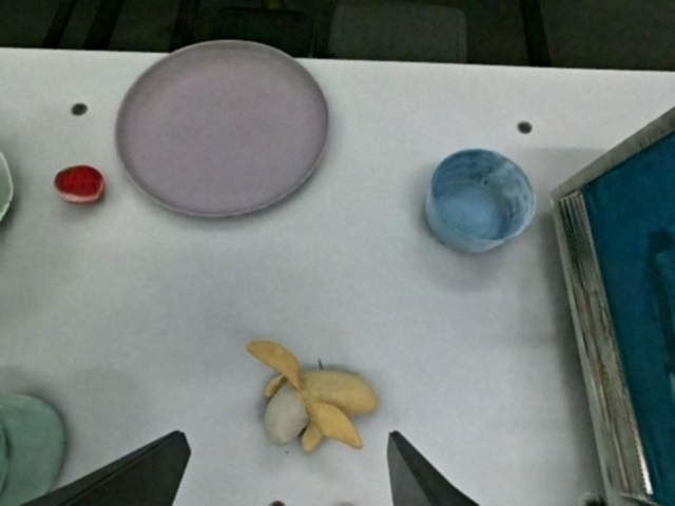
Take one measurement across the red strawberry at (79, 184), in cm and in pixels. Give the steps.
Physical size: about 4.3 cm
Edges: (79, 165), (79, 204)
Size in pixels = 204 - 165 = 39 px
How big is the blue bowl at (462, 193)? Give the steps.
Physical size: about 11.7 cm
Edges: (427, 200), (535, 200)
Size in pixels = 535 - 427 = 108 px
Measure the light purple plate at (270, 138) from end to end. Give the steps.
Physical size: about 27.1 cm
Edges: (113, 128), (328, 128)
Size in pixels = 328 - 113 = 215 px
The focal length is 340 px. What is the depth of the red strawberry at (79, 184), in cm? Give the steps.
Depth = focal length * physical size / size in pixels = 340 * 4.3 / 39 = 37.5 cm
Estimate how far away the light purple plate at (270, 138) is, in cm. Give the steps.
Depth = focal length * physical size / size in pixels = 340 * 27.1 / 215 = 42.9 cm
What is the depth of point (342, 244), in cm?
40.6
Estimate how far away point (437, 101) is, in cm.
47.8
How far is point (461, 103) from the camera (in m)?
0.479
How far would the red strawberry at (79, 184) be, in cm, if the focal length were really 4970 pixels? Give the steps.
Depth = focal length * physical size / size in pixels = 4970 * 4.3 / 39 = 548.0 cm
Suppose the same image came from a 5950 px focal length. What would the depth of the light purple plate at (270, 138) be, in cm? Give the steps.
Depth = focal length * physical size / size in pixels = 5950 * 27.1 / 215 = 750.0 cm
